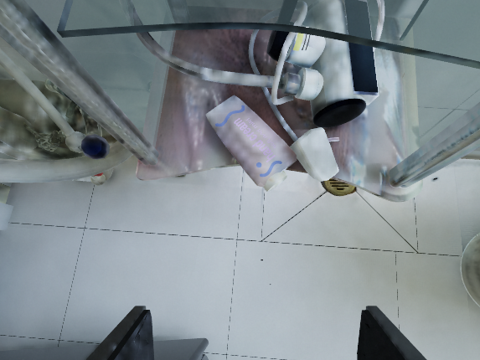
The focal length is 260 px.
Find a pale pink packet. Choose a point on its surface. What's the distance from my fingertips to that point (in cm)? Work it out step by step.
Where the fingertips would meet: pixel (255, 337), depth ≈ 9.7 cm
Pale pink packet: pixel (260, 144), depth ≈ 32.4 cm
Ahead = object depth - fingertip depth = 32.4 - 9.7 = 22.7 cm
Right of the fingertips ≈ 0.6 cm
Down from the fingertips ≈ -12.9 cm
Total distance = sqrt(ahead^2 + right^2 + down^2) = sqrt(22.7^2 + 0.6^2 + (-12.9)^2) = 26.1 cm
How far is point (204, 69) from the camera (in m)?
0.297
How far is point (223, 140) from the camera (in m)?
0.332
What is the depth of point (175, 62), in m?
0.293
